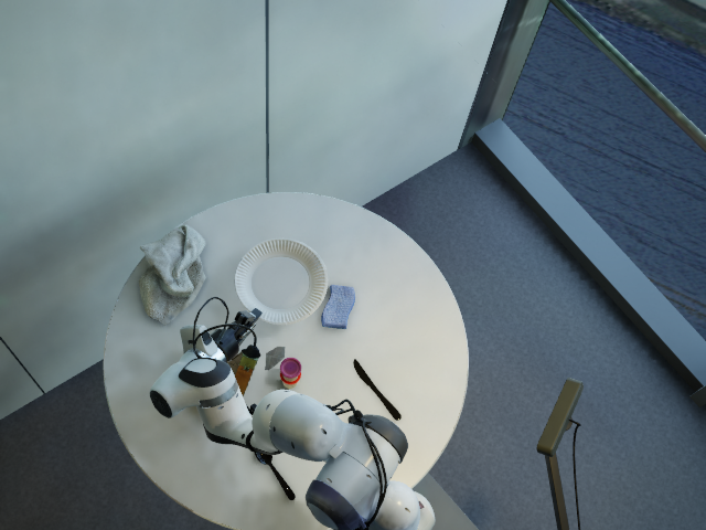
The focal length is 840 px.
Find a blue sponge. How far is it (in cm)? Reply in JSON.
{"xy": [335, 316], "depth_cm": 213.8}
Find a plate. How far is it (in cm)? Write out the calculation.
Pixel: (260, 281)
Edge pixels: (233, 281), (327, 281)
Size in pixels = 327 - 233 = 94 px
Real size ≈ 22.5 cm
Distance = focal length × real size / size in pixels = 840 × 22.5 / 94 = 201.1 cm
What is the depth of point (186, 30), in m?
2.006
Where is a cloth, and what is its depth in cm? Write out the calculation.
Pixel: (180, 254)
Edge pixels: (172, 231), (172, 319)
Size in pixels = 319 - 231 = 88 px
Real size ≈ 23.0 cm
Distance = focal length × real size / size in pixels = 840 × 23.0 / 88 = 219.5 cm
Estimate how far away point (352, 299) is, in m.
2.161
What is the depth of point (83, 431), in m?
3.055
